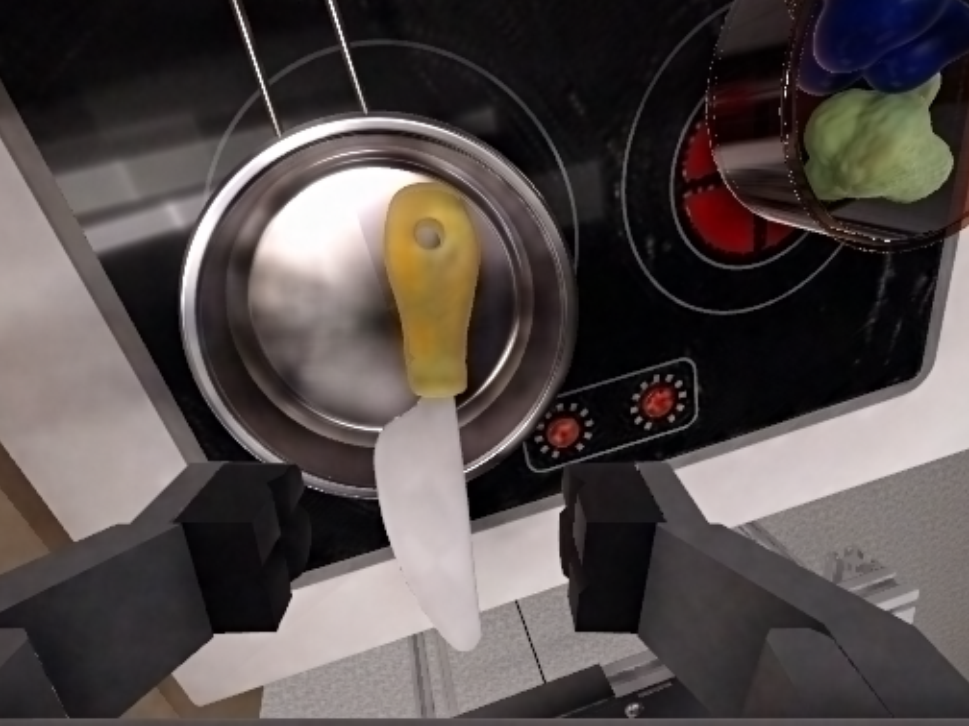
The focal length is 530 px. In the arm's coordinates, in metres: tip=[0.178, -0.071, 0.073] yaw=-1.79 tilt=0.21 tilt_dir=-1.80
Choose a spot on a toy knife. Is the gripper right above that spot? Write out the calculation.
Toy knife: pixel (402, 459)
Going straight down, the gripper lands at: (394, 337)
Gap right in the image ≈ -0.002 m
Gap up in the image ≈ -0.027 m
Image right, in the arm's axes = (cos(yaw), sin(yaw)) = (cos(-1.79), sin(-1.79)) = (-0.217, -0.976)
Image up, in the arm's axes = (-sin(yaw), cos(yaw)) = (0.976, -0.217)
Move = gap right · image right + gap up · image up = -0.002 · (-0.217, -0.976) + (-0.027) · (0.976, -0.217) = (-0.026, 0.008) m
Target = tip + move = (0.178, -0.071) + (-0.026, 0.008) = (0.152, -0.063) m
Distance to move = √((-0.026)² + 0.008²) = 0.027 m
Lined up (within 0.02 m)? 0.027 ≥ 0.02, so no
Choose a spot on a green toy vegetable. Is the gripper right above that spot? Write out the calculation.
Green toy vegetable: pixel (846, 160)
Going straight down, the gripper lands at: (394, 337)
Gap right in the image ≈ 0.122 m
Gap up in the image ≈ 0.049 m
Image right, in the arm's axes = (cos(yaw), sin(yaw)) = (cos(-1.79), sin(-1.79)) = (-0.217, -0.976)
Image up, in the arm's axes = (-sin(yaw), cos(yaw)) = (0.976, -0.217)
Move = gap right · image right + gap up · image up = 0.122 · (-0.217, -0.976) + 0.049 · (0.976, -0.217) = (0.021, -0.130) m
Target = tip + move = (0.178, -0.071) + (0.021, -0.130) = (0.199, -0.201) m
Distance to move = √(0.021² + (-0.130)²) = 0.132 m
Lined up (within 0.02 m)? 0.132 ≥ 0.02, so no
